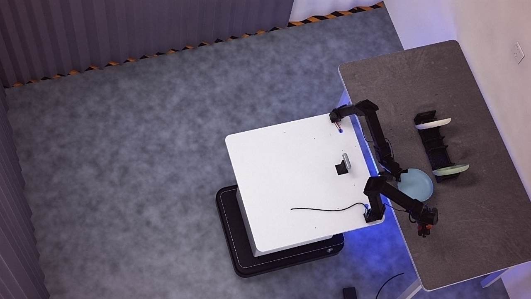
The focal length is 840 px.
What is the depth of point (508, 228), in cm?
455.5
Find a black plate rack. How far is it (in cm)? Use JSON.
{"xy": [435, 138], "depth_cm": 464.1}
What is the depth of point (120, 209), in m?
5.15
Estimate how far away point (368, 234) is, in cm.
526.5
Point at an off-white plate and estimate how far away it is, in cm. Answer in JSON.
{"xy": [448, 120], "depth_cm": 458.2}
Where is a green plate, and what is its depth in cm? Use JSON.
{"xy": [451, 169], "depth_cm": 444.8}
